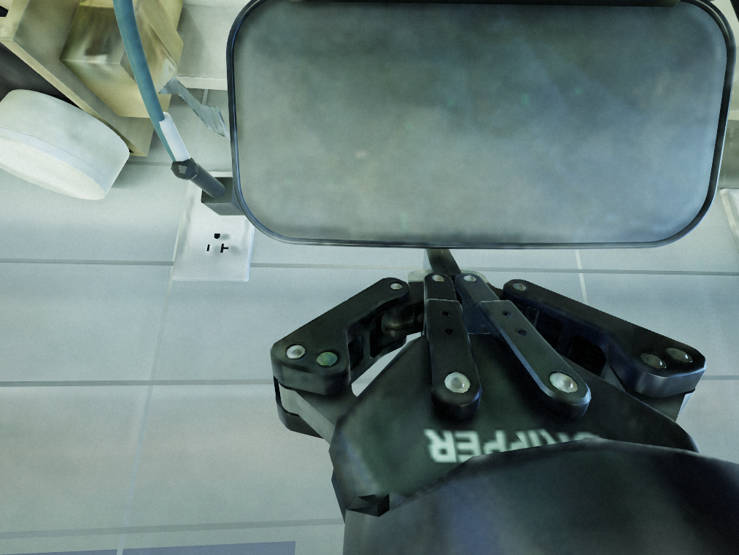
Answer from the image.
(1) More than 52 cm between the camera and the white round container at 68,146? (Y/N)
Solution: N
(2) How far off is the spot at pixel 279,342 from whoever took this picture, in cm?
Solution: I'd say 9.3 cm.
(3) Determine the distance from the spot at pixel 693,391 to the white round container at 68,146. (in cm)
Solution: That's roughly 36.3 cm.
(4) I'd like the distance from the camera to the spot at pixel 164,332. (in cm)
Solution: 28.3 cm, roughly.
